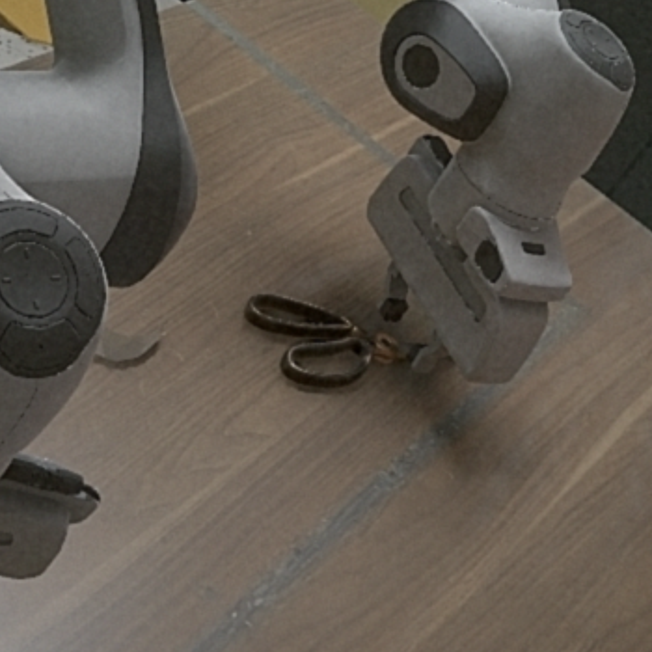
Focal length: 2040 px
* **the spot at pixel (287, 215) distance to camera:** 1.69 metres
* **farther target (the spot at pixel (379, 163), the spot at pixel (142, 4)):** the spot at pixel (379, 163)
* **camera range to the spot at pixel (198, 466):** 1.39 metres
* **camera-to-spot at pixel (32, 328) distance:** 0.79 metres
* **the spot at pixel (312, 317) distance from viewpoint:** 1.58 metres
